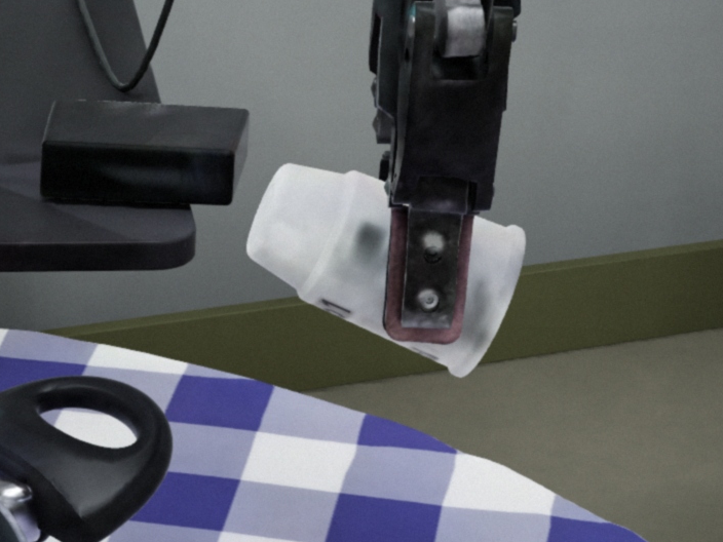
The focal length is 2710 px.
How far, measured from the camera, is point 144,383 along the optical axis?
45.25 inches

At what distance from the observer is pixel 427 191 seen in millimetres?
697

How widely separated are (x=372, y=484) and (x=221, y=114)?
32.7 cm

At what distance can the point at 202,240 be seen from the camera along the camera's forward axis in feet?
8.995

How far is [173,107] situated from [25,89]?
131mm

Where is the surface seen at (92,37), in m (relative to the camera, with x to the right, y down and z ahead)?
(-0.151, -0.131, 1.522)

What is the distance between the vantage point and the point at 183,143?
1308mm

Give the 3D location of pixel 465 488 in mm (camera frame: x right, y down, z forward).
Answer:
(41, 86, 1078)

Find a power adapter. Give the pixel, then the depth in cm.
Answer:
(119, 159), 130.2 cm

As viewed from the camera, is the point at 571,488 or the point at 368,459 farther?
the point at 571,488

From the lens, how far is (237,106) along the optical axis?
2700mm

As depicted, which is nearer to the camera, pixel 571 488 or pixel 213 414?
pixel 213 414

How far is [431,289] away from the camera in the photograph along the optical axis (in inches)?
28.54

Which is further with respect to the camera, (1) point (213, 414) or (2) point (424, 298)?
(1) point (213, 414)

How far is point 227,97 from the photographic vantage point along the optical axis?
8.827 feet

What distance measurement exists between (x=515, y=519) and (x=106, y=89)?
1.613 ft

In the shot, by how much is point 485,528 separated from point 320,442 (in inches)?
3.61

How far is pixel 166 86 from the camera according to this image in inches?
104.57
